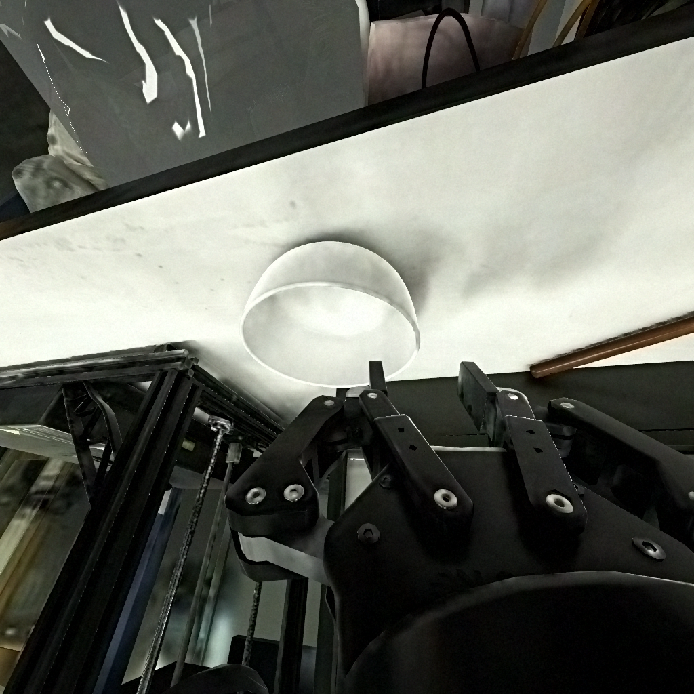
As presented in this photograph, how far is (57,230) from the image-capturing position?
183 mm

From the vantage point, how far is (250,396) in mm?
385

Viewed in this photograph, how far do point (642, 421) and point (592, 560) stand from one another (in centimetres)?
27.8

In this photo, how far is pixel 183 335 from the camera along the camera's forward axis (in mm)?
274

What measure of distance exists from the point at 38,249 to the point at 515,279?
1.078ft

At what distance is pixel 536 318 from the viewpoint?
9.04 inches

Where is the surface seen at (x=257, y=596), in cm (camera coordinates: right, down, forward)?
(-11.8, 32.6, 37.6)

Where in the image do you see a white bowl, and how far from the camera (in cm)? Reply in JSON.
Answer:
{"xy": [306, 320], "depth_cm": 23.9}

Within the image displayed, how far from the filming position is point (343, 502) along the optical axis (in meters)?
0.27

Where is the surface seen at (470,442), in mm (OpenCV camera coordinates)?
(113, 87, 262)

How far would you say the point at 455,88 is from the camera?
12.9 centimetres

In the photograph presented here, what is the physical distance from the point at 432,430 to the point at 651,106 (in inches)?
9.94

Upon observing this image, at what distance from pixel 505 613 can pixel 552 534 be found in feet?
0.14

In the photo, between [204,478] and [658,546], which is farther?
[204,478]

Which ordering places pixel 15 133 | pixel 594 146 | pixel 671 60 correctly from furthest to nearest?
pixel 15 133, pixel 594 146, pixel 671 60

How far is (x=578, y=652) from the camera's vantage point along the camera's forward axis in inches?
1.15

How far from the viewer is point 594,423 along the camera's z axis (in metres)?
0.10

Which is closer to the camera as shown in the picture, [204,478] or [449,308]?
[449,308]

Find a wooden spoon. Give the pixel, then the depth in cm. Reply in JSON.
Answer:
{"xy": [581, 358], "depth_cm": 25.6}
